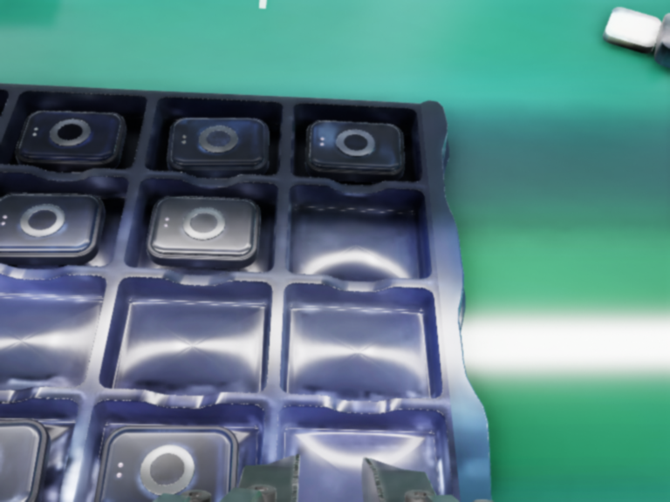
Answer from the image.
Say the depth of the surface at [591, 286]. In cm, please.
38.7
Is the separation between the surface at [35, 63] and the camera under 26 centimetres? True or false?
False.
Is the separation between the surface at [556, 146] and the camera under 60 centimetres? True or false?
True.
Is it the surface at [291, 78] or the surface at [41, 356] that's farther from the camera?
surface at [291, 78]
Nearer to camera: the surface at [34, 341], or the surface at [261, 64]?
surface at [34, 341]
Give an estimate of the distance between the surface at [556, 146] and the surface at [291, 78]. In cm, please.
15.9
